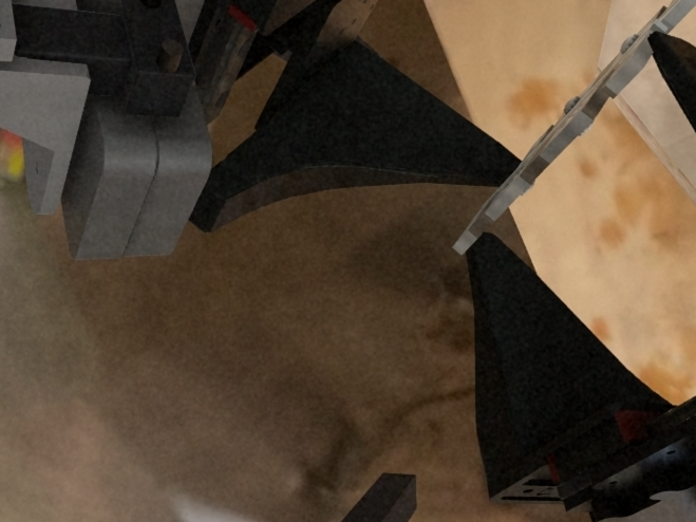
1. From where the camera stands, is the grey slotted metal blade near (511, 189) or point (138, 82) closer?
point (138, 82)
2. Can you tell how far point (609, 516) is from the camera? [centimetres] Round it.
21
3. Of point (146, 13) and point (566, 365), which sits deeper in the scene?
point (566, 365)
4. How distant is the grey slotted metal blade near (511, 189) from point (566, 365)? [centimetres] Round it.
6
